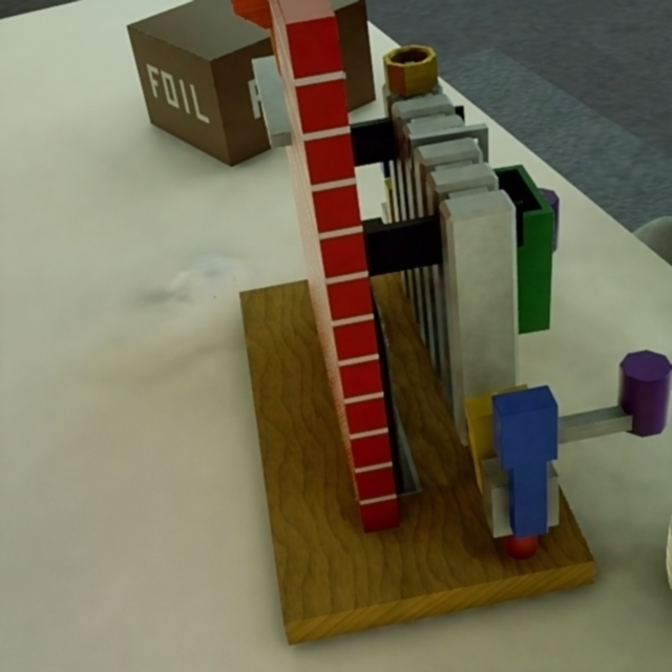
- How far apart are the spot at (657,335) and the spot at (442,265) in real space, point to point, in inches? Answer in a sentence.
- The vector from the spot at (657,335) to the spot at (442,265) has a length of 6.6 inches.
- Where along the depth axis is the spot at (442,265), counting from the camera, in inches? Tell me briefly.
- The spot at (442,265) sits 15.1 inches from the camera.
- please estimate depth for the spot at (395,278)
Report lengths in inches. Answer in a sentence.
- The spot at (395,278) has a depth from the camera of 21.4 inches.
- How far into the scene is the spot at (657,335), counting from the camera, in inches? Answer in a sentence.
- The camera sees the spot at (657,335) at a depth of 19.8 inches.
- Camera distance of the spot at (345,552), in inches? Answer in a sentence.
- Measured from the camera, the spot at (345,552) is 15.7 inches away.
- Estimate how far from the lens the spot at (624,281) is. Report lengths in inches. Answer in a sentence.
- The spot at (624,281) appears at a camera distance of 21.3 inches.
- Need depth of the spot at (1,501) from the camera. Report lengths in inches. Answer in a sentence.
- From where the picture was taken, the spot at (1,501) is about 18.4 inches away.
